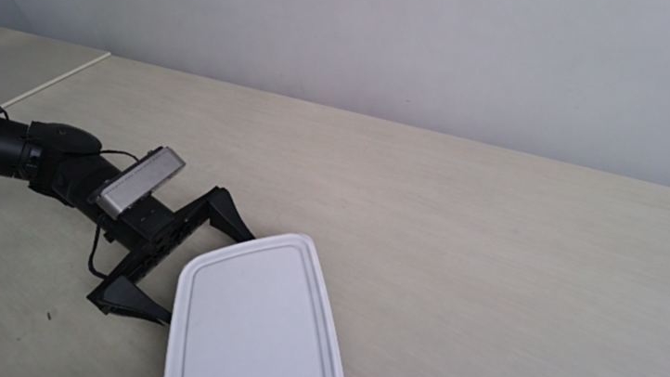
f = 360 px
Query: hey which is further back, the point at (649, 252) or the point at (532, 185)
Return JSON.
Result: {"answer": "point at (532, 185)"}
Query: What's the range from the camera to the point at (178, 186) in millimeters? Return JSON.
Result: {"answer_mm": 538}
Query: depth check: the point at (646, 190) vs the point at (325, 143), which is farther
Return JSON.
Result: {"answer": "point at (325, 143)"}
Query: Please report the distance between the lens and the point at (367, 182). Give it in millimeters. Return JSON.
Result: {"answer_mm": 494}
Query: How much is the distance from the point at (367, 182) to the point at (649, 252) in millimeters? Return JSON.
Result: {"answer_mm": 311}
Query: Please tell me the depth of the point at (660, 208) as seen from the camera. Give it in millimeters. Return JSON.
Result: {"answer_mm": 407}
